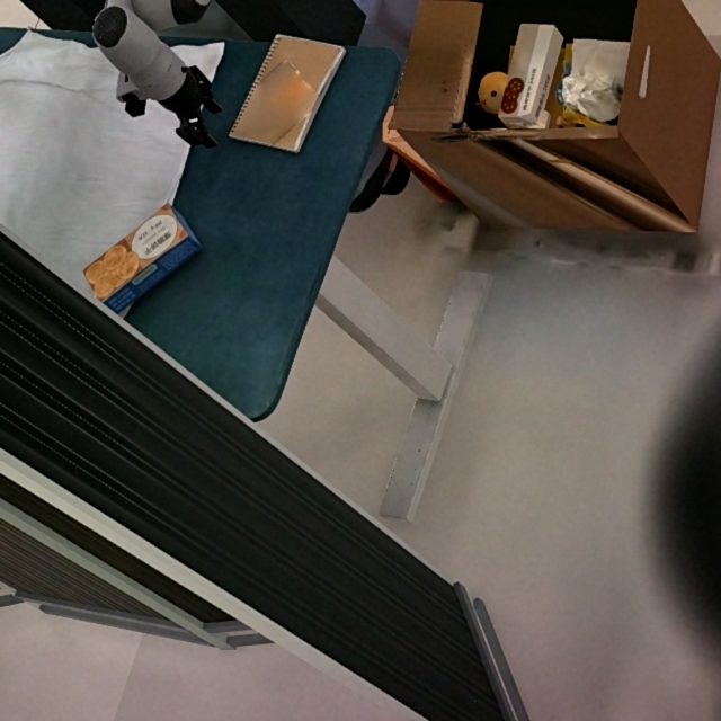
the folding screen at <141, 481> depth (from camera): 3.0 meters.
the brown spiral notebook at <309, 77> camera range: 4.0 meters.
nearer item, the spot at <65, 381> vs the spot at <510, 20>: The spot at <65, 381>.
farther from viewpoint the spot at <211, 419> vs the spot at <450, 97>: The spot at <450, 97>.
